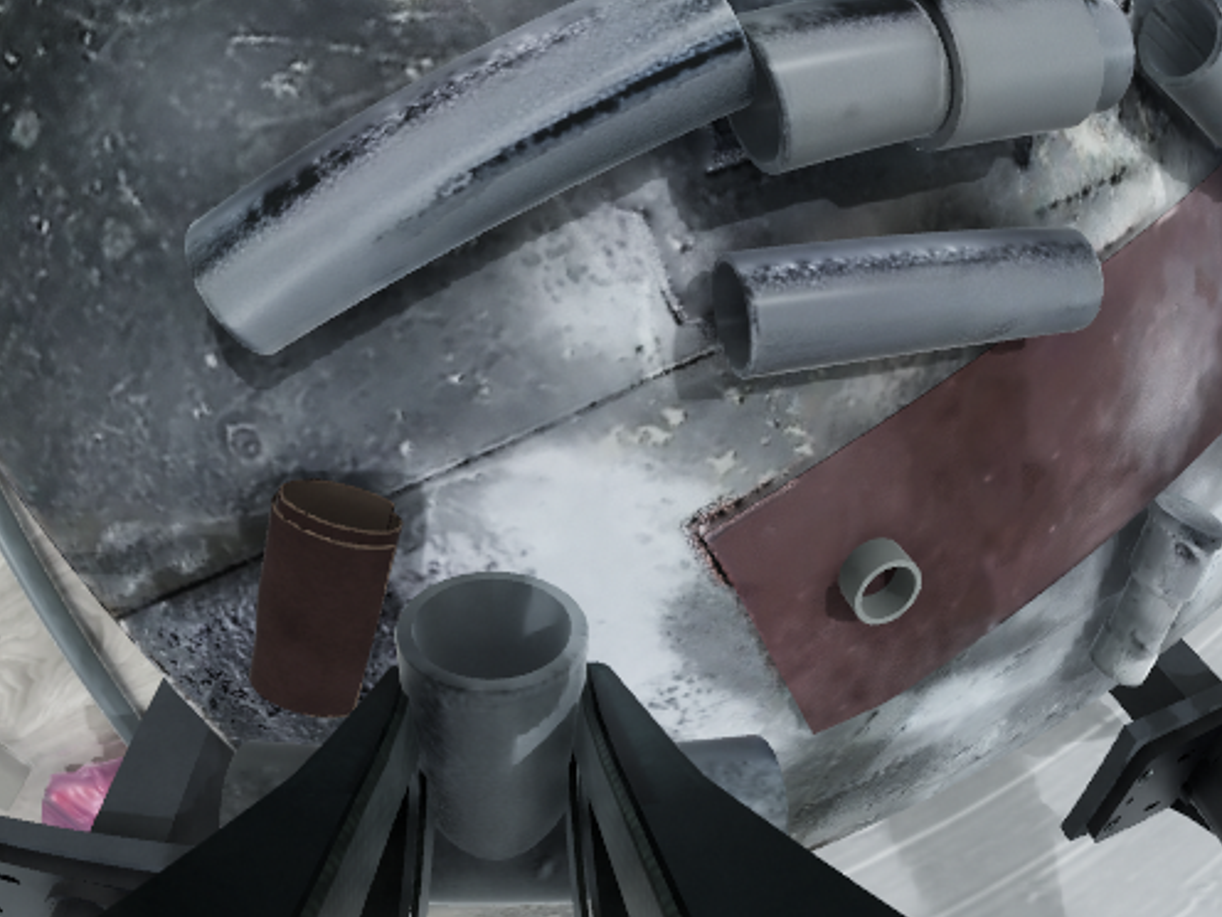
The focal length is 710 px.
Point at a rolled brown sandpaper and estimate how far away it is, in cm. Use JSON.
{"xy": [346, 570], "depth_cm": 15.8}
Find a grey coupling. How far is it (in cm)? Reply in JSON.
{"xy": [861, 67], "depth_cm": 10.0}
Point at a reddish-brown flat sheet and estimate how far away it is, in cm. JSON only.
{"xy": [1075, 457], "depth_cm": 16.9}
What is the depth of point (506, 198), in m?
0.117
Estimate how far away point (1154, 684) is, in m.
0.277
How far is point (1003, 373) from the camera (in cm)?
15.8
